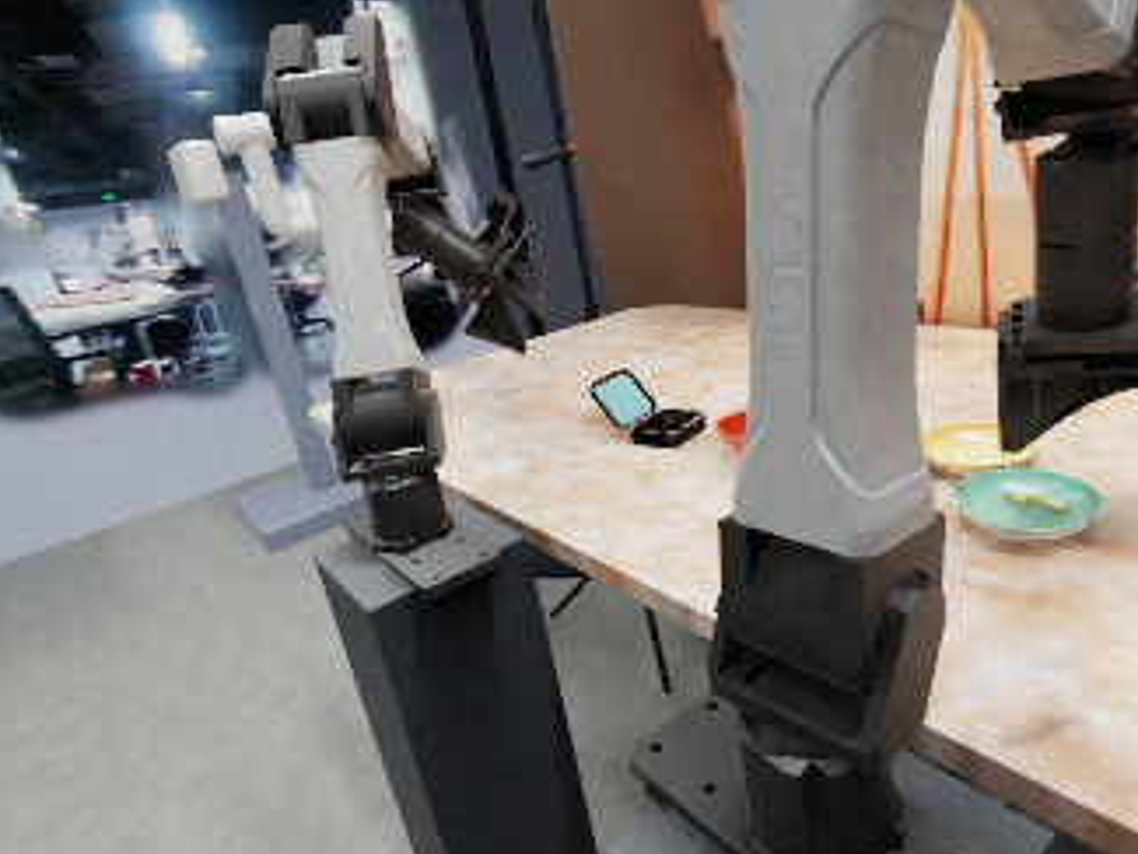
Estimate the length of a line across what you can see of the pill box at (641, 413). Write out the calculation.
Actual span ≈ 12.9 cm
Opposite edges: (590, 385), (689, 439)
Span in pixels = √((689 - 590)² + (439 - 385)²) = 113 px
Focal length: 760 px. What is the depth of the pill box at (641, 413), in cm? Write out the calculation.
Distance = focal length × actual span / span in pixels = 760 × 12.9 / 113 = 86.8 cm
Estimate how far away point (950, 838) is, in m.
0.32
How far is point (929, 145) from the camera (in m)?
1.00
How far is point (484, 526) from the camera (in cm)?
68.9
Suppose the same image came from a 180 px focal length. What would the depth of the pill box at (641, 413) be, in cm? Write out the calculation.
Distance = focal length × actual span / span in pixels = 180 × 12.9 / 113 = 20.5 cm
